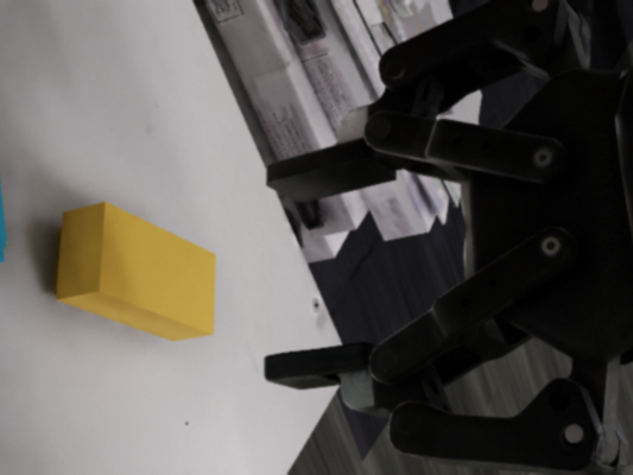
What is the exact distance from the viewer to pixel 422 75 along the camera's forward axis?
13.66 inches

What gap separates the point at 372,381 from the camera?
1.085 ft

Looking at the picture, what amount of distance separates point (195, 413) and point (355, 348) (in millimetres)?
137

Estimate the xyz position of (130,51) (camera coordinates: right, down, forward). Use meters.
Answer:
(-0.074, -0.074, 0.457)

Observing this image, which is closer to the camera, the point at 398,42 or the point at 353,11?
the point at 353,11

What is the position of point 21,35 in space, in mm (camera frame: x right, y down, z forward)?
(-104, -71, 404)

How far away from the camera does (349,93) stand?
1.062m

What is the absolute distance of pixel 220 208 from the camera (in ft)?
1.616

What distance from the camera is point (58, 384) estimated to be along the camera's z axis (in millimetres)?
389

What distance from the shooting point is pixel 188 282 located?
0.422 m

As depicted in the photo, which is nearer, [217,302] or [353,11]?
[217,302]

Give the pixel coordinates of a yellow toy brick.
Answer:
(111,278)

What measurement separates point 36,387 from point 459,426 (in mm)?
149

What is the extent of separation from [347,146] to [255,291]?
0.163 metres

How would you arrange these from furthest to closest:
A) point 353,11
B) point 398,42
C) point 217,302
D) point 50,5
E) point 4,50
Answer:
point 398,42
point 353,11
point 217,302
point 50,5
point 4,50

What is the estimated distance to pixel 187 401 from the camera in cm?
44.8

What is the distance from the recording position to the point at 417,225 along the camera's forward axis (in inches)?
44.12

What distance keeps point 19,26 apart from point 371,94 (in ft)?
2.231
